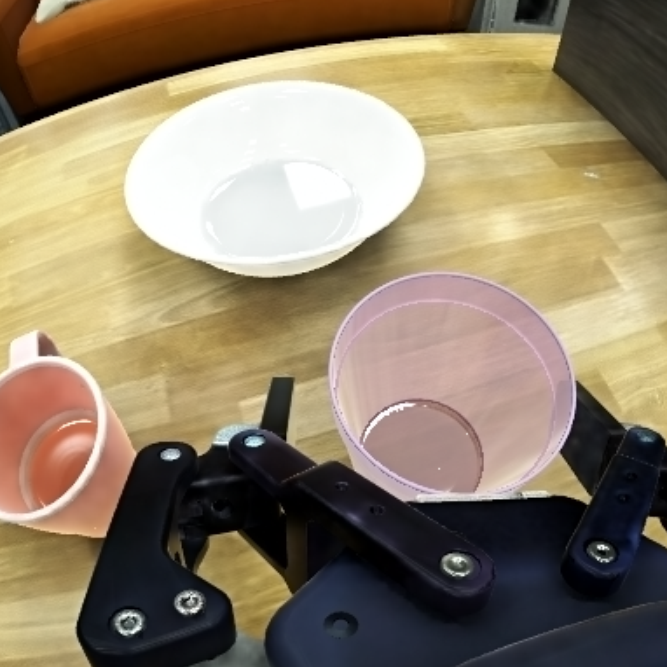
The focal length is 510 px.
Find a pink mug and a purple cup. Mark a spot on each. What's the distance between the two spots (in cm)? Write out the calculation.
Pink mug: at (65, 432), depth ≈ 19.6 cm
Purple cup: at (423, 390), depth ≈ 21.6 cm
Offset across the image ≈ 15.4 cm
Depth offset = 21.6 − 19.6 = 2.0 cm
Distance = √(offset across the image² + depth offset²) = √(15.4² + 2.0²) = 15.5 cm
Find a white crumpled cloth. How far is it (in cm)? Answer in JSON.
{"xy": [48, 7], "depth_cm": 126.2}
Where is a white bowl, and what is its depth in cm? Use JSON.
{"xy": [353, 178], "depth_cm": 29.0}
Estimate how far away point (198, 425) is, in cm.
22.7
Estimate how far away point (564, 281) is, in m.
0.261
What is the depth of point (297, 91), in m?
0.283
